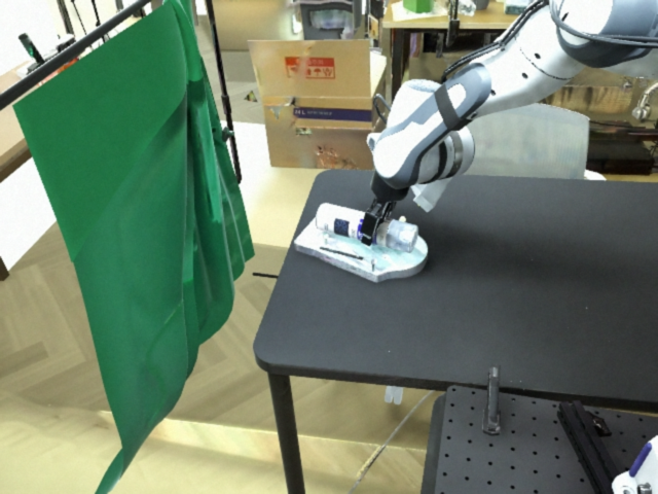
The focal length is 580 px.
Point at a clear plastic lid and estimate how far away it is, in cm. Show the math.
Location: (406, 239)
Opposite edges: (398, 250), (405, 222)
Span in the image = √((405 − 398)² + (250 − 222)²) = 29 px
Actual span ≈ 5.8 cm
Depth = focal length × actual span ÷ span in the image = 580 × 5.8 ÷ 29 = 116.0 cm
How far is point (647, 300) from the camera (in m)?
1.089
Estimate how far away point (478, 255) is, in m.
1.220
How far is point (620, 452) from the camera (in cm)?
81.9
